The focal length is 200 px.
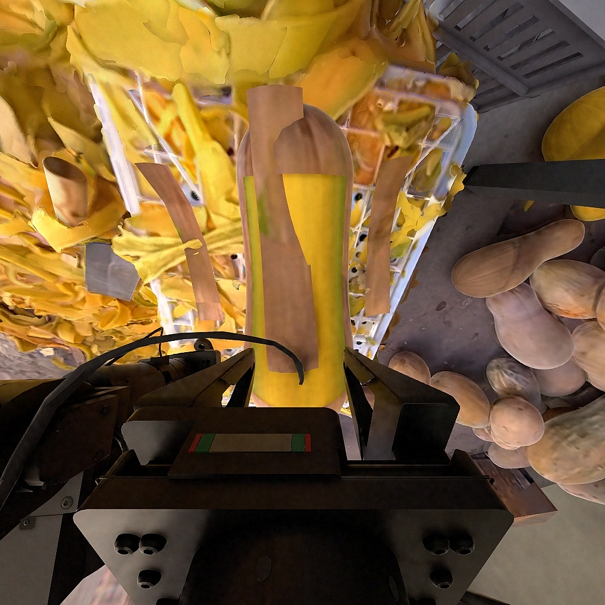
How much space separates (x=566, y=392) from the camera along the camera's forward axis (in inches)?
26.66

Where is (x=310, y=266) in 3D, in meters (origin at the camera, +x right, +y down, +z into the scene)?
(0.006, -0.028, 0.153)

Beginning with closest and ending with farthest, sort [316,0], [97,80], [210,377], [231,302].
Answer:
[210,377]
[316,0]
[97,80]
[231,302]

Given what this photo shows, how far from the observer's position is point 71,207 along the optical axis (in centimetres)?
20.9

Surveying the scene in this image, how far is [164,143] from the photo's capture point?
191 mm

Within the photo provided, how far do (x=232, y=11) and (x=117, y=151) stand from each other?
0.148m

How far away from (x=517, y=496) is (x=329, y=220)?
1.778 m

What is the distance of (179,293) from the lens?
0.275 meters

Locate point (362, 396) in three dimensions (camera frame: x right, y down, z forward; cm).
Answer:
(3.7, 5.8, 12.5)

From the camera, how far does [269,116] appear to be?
0.394 feet

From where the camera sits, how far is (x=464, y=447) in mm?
1136

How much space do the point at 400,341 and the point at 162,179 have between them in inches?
29.84

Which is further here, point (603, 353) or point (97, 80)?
point (603, 353)

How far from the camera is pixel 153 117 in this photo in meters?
0.178

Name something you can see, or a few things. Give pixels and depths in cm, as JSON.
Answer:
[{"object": "squash", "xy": [491, 261], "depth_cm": 45.8}]

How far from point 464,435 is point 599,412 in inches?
23.85

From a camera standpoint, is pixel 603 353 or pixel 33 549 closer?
pixel 33 549

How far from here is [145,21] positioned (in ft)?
0.453
